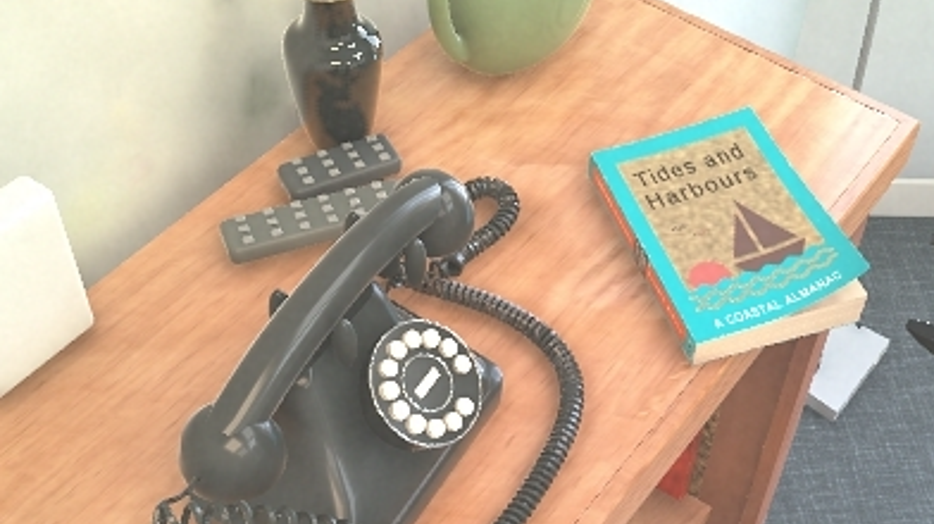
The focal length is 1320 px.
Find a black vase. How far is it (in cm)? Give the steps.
Position in the image: (341, 101)
Edges: (283, 61), (381, 37)
Apparent size = √((381 − 283)² + (61 − 37)²) = 101 px
Real size ≈ 7.1 cm
Distance = focal length × real size ÷ apparent size = 1320 × 7.1 ÷ 101 = 92.8 cm
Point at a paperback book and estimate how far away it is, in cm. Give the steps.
Position in the image: (782, 265)
Edges: (646, 280), (809, 190)
Apparent size = √((809 − 646)² + (280 − 190)²) = 186 px
Real size ≈ 14.1 cm
Distance = focal length × real size ÷ apparent size = 1320 × 14.1 ÷ 186 = 100.1 cm
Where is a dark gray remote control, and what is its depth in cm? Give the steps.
Position in the image: (370, 151)
Edges: (283, 185), (395, 152)
Apparent size = √((395 − 283)² + (185 − 152)²) = 117 px
Real size ≈ 8.6 cm
Distance = focal length × real size ÷ apparent size = 1320 × 8.6 ÷ 117 = 97.0 cm
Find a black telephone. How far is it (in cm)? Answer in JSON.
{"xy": [225, 463], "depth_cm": 69.1}
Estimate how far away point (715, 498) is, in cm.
156.7
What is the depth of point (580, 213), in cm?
99.0
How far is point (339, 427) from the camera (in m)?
0.752
